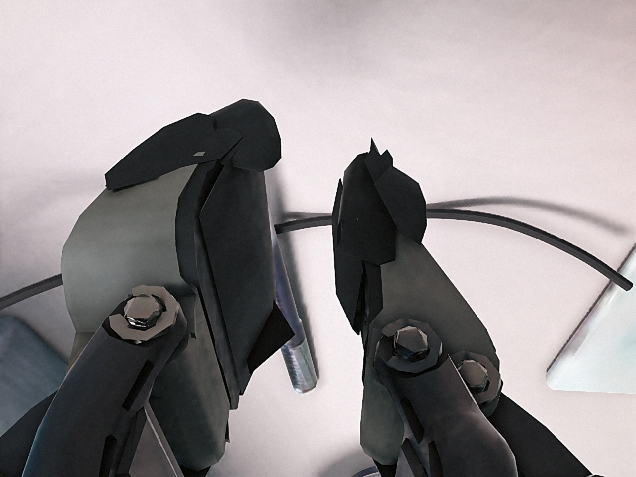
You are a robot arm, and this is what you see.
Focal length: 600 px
point (618, 316) horizontal offset from tool tip (centimeters) ... right: 12.4
L/R offset from the jaws to point (20, 17) (centimeters) ... left: 8.9
gripper approach offset of the dark cable at (576, 251) (centimeters) ... 4.2
required lateral move for the dark cable at (576, 251) ... right
lateral gap from the jaws to point (591, 420) (centimeters) ... right: 14.3
fingertip plane to point (591, 420) (centimeters) ... 4.3
